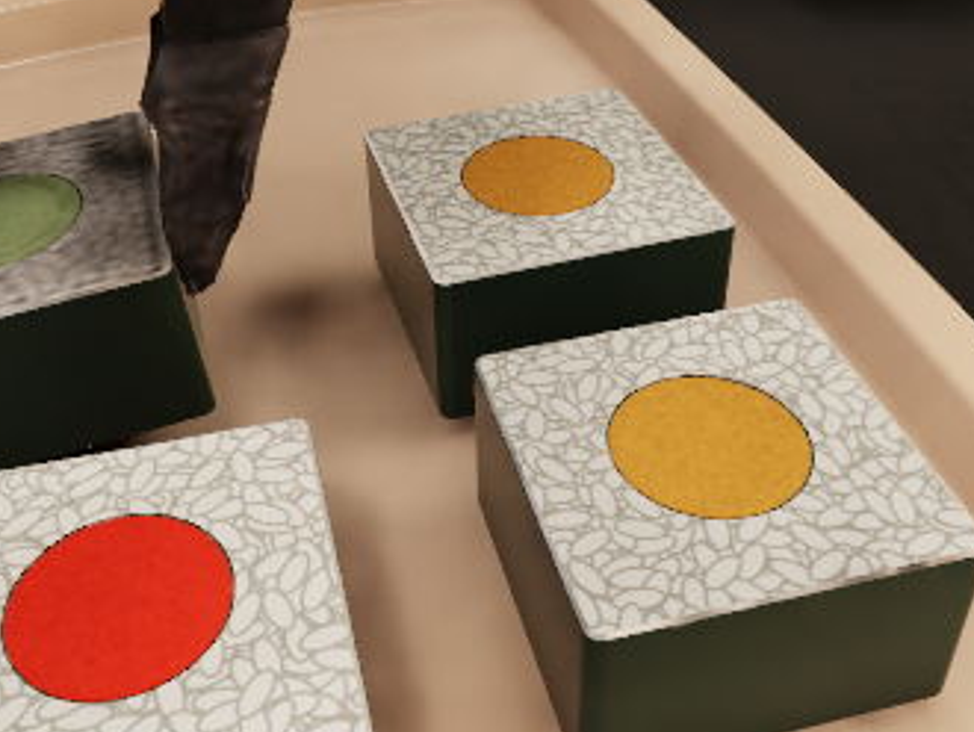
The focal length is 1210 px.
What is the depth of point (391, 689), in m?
0.118
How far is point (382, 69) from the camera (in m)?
0.225
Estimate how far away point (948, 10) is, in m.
0.247
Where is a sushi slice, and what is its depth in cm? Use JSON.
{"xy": [724, 559], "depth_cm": 10.2}
